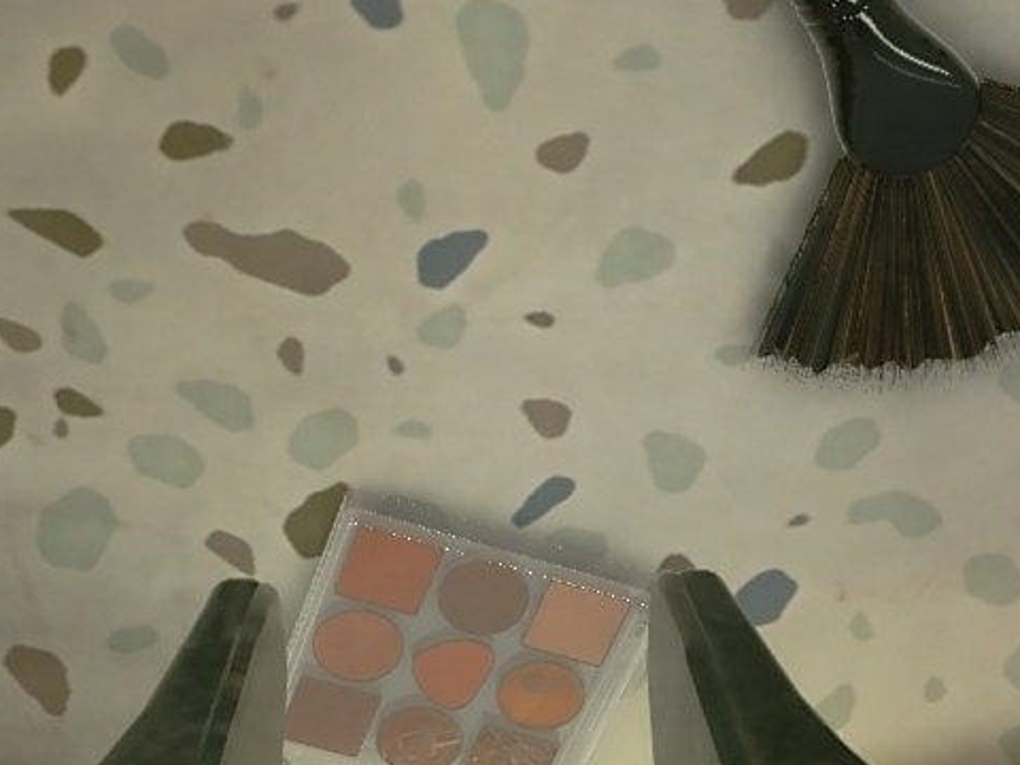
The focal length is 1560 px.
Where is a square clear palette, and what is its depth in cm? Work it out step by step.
Position in the image: (449, 698)
Endpoints: (297, 619), (622, 713)
Apparent span = √((622 − 297)² + (713 − 619)²) = 338 px
True span ≈ 7.2 cm
Depth = focal length × true span ÷ apparent span = 1560 × 7.2 ÷ 338 = 33.2 cm
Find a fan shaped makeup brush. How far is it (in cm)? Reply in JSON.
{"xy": [984, 226], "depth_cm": 27.9}
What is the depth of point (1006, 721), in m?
0.349
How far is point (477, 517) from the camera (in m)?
0.322
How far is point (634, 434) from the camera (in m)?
0.313
